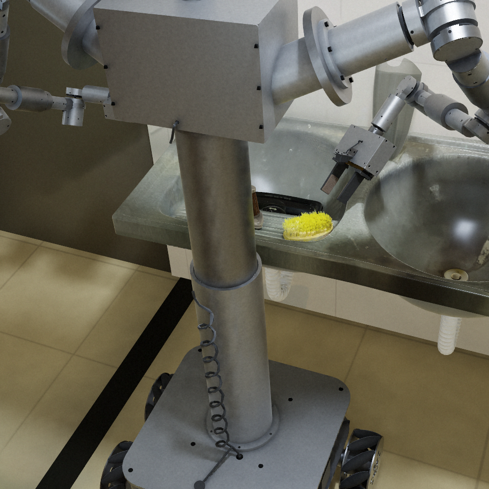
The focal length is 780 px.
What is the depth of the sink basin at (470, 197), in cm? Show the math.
Actual size ≈ 29.8 cm
Opposite edges: (450, 152), (450, 268)
Apparent size = 268 - 152 = 116 px
Distance = focal length · actual size / apparent size = 780 · 29.8 / 116 = 200.4 cm
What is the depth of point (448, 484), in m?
2.177
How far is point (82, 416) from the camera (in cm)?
247.2
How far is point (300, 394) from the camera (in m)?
2.098
